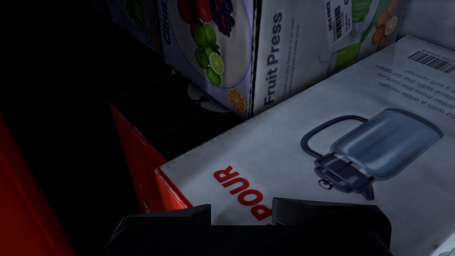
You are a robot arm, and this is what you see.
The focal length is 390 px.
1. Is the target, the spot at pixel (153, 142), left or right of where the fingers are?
Left.
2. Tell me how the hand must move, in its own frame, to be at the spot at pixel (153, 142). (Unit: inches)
2.2 inches to the left, 0.4 inches up, 3.4 inches forward.
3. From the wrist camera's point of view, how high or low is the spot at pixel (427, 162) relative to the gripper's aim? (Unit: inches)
0.6 inches up.
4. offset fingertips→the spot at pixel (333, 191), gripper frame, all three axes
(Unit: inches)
1.9 inches to the right, 0.2 inches up, 0.7 inches forward.
